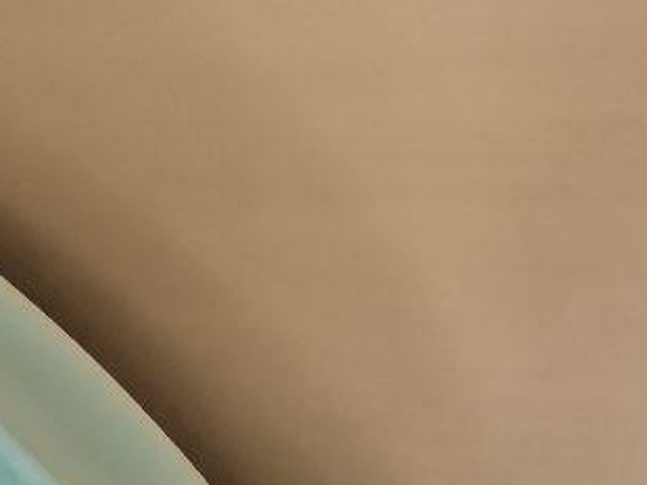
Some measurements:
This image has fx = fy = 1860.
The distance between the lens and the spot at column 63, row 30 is 132 mm.
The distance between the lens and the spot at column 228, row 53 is 126 mm.
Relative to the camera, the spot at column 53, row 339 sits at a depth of 130 mm.
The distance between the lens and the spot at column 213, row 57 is 127 mm.
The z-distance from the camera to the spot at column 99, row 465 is 121 mm.
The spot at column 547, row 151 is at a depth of 118 mm.
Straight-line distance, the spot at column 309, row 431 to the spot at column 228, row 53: 28 mm.
